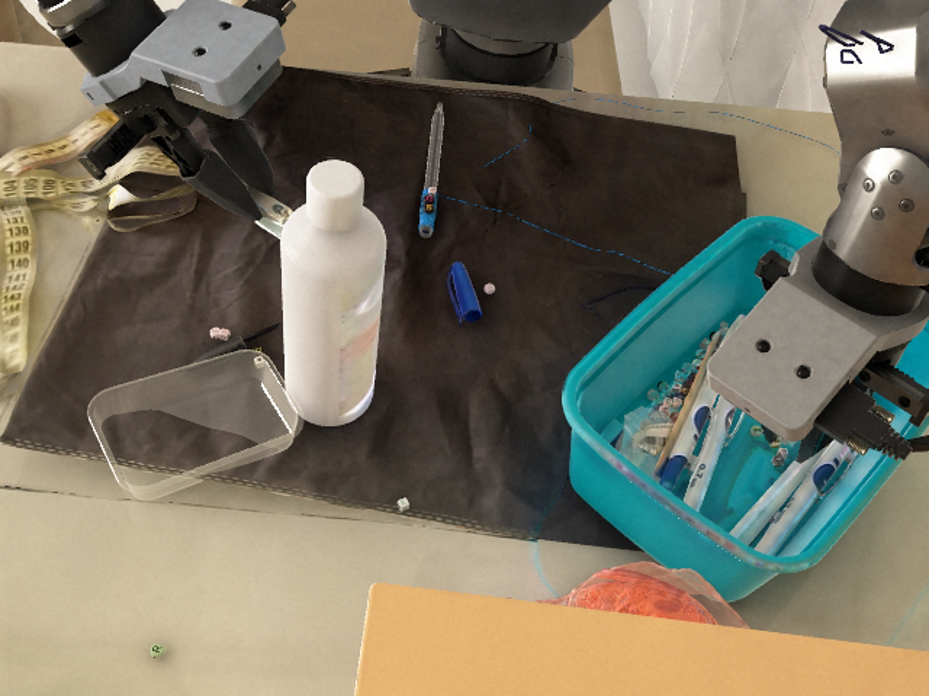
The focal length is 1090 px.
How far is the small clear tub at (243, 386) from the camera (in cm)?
55.1
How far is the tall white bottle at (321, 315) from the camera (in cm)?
53.4
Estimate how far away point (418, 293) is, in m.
0.659
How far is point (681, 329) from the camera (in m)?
0.623
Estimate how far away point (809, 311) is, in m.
0.463
